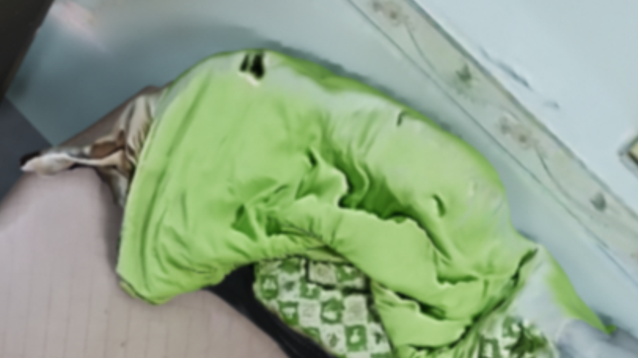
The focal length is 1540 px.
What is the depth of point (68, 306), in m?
2.647
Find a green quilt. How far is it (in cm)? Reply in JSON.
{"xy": [453, 278], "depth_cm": 256.7}
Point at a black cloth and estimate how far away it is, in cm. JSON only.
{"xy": [233, 284], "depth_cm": 274.0}
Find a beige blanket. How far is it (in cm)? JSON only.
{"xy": [120, 148], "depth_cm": 274.9}
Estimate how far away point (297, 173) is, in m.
2.635
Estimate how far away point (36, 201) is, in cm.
275.6
